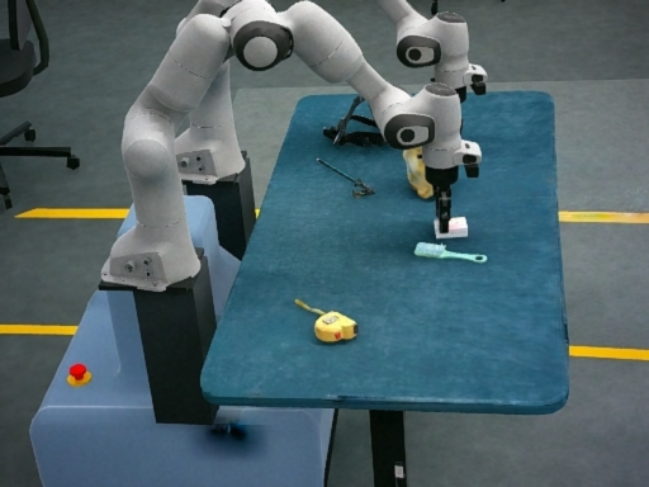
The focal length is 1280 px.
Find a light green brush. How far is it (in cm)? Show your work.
Position in the image: (434, 253)
Endpoints: (416, 248), (486, 256)
Size in pixels = √((486 − 416)² + (256 − 248)²) = 70 px
True size ≈ 15.9 cm
Depth = focal length × true size ÷ size in pixels = 1280 × 15.9 ÷ 70 = 290.7 cm
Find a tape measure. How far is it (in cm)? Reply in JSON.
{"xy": [335, 325], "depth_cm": 261.0}
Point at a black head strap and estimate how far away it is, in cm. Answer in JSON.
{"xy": [336, 133], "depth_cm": 339.3}
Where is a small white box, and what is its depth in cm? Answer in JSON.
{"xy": [456, 231], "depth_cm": 293.8}
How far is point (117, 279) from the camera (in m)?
2.870
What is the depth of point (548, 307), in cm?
267.4
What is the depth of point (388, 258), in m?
2.891
